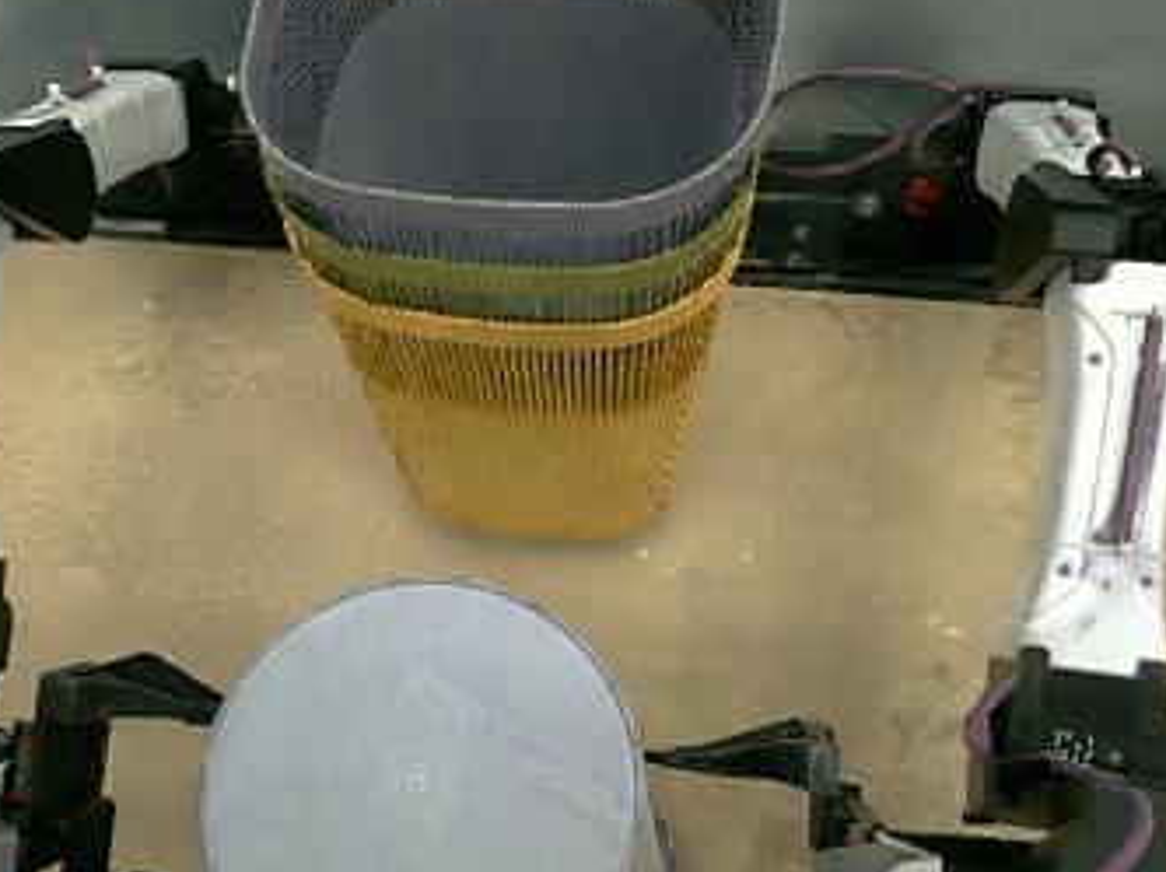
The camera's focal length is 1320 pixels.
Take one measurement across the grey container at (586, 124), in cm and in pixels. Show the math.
Actual span ≈ 25.4 cm
Edge pixels: (248, 21), (780, 51)
Span in the image = √((780 − 248)² + (51 − 21)²) = 533 px
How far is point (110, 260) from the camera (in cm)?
107.3
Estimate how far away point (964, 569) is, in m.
0.89
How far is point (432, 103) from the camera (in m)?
0.83
